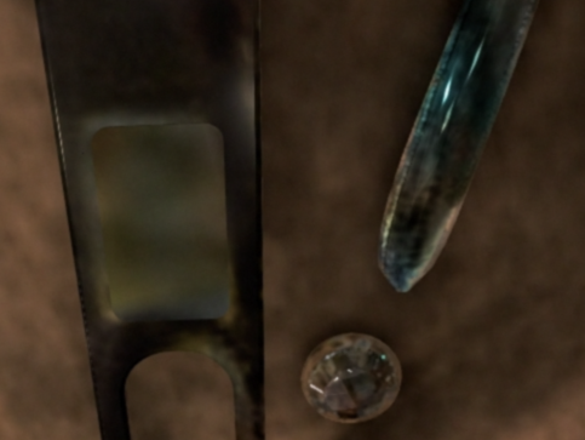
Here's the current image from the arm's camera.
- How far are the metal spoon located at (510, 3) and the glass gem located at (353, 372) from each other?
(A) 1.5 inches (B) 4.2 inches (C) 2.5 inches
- C
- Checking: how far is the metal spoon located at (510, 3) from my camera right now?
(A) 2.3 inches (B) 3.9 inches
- B
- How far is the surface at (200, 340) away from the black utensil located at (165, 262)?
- 0.5 inches.
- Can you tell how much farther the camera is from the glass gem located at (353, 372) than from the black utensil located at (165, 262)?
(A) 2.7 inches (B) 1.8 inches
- B
